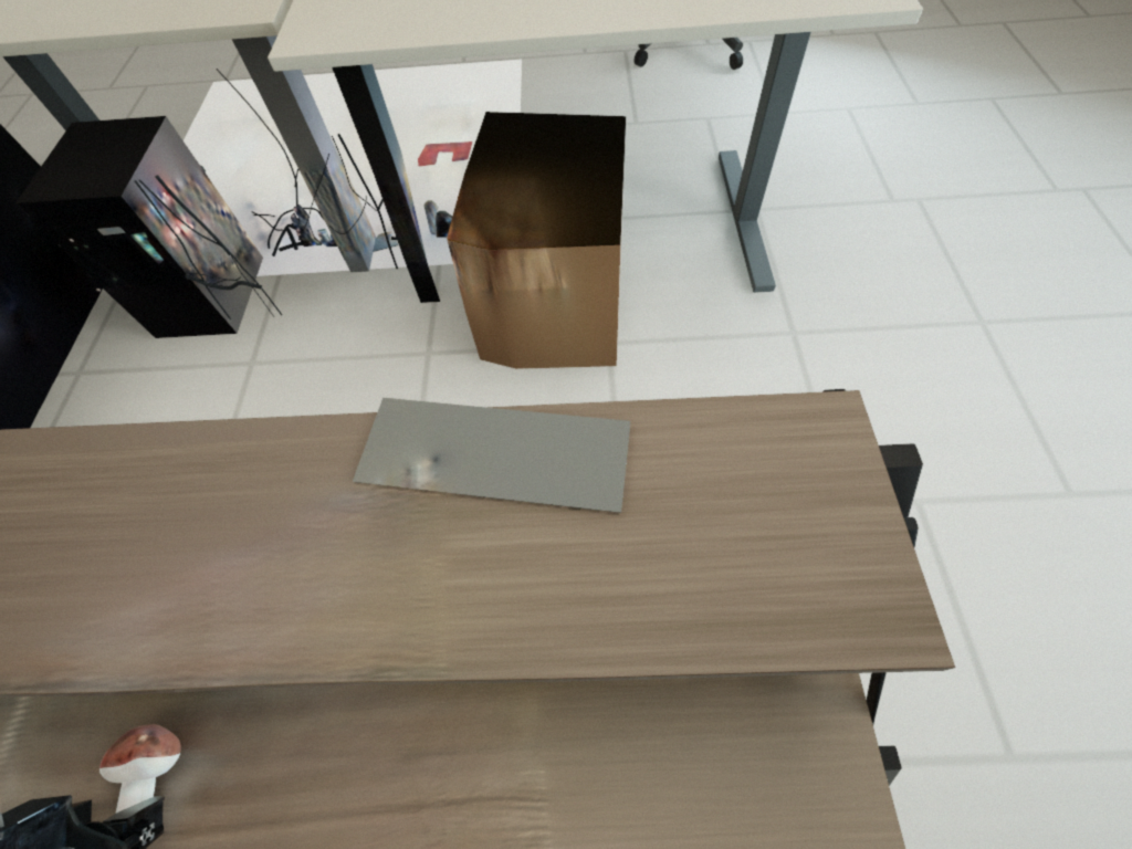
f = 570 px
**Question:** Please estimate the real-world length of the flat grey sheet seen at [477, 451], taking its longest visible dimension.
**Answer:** Somewhere around 7.8 inches.

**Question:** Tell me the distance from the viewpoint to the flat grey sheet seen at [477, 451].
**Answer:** Close to 16.9 inches.

